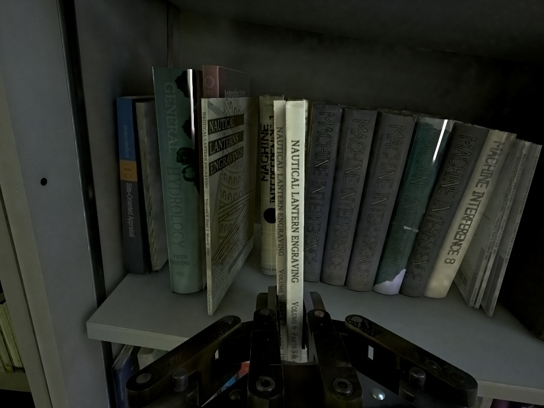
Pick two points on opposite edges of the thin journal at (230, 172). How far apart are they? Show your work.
True size: about 24.4 cm
Edges: (230, 97), (230, 286)
Size in the image = 286 - 97 = 189 px
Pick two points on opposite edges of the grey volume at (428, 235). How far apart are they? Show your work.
True size: about 25.3 cm
Edges: (405, 295), (473, 124)
Size in the image = sqrt((473 - 405)^2 + (295 - 124)^2) = 184 px
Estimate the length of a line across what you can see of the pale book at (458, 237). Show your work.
True size: about 25.0 cm
Edges: (434, 297), (503, 131)
Size in the image = sqrt((503 - 434)^2 + (297 - 131)^2) = 180 px
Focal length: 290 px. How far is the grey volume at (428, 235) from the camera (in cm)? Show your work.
Distance from the camera = focal length * true size / size in the image = 290 * 25.3 / 184 = 39.9 cm
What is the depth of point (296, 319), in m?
0.159
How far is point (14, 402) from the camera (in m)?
0.496
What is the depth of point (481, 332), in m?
0.390
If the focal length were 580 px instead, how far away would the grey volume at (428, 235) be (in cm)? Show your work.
Distance from the camera = focal length * true size / size in the image = 580 * 25.3 / 184 = 79.8 cm
